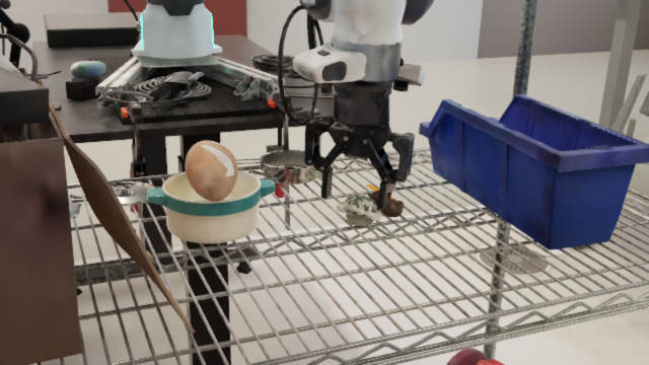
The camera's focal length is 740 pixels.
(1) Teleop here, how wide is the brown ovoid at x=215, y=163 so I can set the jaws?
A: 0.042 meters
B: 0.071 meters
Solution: B
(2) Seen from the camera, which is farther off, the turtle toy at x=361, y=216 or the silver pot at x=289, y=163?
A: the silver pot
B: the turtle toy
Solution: A
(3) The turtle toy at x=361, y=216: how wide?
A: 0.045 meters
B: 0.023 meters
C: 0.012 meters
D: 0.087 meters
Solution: A
